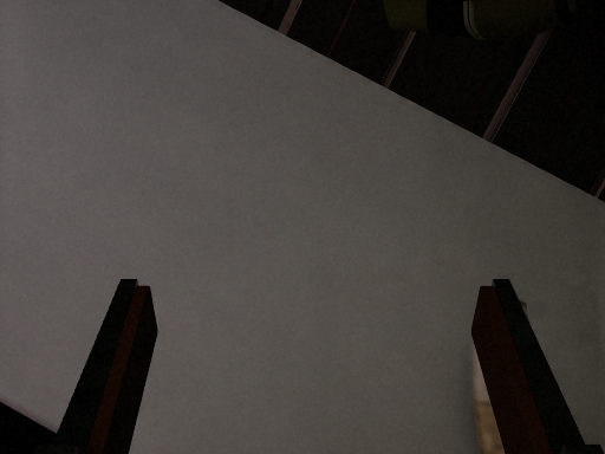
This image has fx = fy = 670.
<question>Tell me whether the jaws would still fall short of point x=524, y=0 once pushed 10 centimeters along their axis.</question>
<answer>Yes.</answer>
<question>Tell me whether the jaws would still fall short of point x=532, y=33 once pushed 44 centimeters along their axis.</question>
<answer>No.</answer>
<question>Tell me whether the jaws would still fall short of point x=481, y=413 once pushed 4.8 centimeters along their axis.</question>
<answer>Yes.</answer>
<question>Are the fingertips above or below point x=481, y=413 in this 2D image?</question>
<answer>Above.</answer>
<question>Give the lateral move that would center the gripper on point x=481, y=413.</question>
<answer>0.08 meters to the right.</answer>
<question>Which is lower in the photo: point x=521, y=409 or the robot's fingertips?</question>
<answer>Point x=521, y=409.</answer>
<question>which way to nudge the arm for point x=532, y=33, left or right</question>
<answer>Right.</answer>
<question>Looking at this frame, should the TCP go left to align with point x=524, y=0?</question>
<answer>No.</answer>
